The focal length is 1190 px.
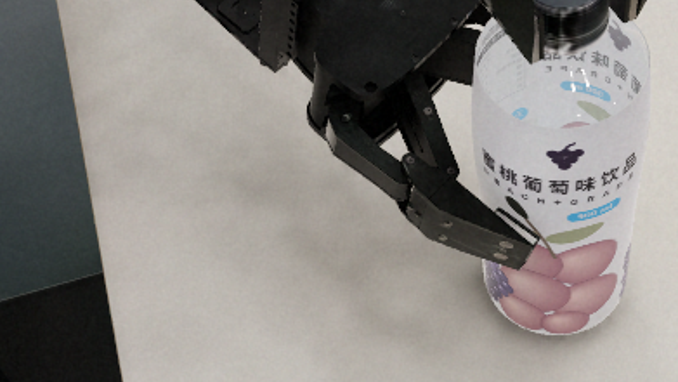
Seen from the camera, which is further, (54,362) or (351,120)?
(54,362)

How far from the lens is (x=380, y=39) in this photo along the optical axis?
47.7 centimetres

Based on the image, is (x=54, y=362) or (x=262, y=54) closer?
(x=262, y=54)

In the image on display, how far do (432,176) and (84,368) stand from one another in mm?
757

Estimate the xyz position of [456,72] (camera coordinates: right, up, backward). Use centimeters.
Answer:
(5.1, 5.1, -51.1)

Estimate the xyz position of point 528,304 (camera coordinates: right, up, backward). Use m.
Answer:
(0.081, -0.049, -0.512)

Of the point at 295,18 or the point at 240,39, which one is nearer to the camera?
the point at 295,18

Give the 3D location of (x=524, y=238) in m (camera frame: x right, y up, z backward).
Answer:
(0.071, -0.018, -0.457)

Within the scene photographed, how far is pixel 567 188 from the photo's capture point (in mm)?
435

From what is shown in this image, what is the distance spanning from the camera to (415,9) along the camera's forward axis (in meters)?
0.48

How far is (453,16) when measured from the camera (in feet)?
1.59

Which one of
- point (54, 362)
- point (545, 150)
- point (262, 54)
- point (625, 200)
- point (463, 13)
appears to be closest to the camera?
point (545, 150)

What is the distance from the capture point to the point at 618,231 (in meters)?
0.47

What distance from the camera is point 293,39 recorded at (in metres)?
0.51

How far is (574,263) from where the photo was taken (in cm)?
47.7

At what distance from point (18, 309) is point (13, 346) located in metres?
0.04

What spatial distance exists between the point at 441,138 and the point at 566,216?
0.06 meters

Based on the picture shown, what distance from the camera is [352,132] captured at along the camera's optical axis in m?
0.48

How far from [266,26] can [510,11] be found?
0.18m

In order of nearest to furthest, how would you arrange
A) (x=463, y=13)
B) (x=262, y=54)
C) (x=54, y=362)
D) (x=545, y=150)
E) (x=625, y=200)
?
(x=545, y=150) < (x=625, y=200) < (x=463, y=13) < (x=262, y=54) < (x=54, y=362)

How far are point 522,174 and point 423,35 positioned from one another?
0.261 ft

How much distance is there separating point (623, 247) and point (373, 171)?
109 mm

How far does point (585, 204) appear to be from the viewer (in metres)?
0.44
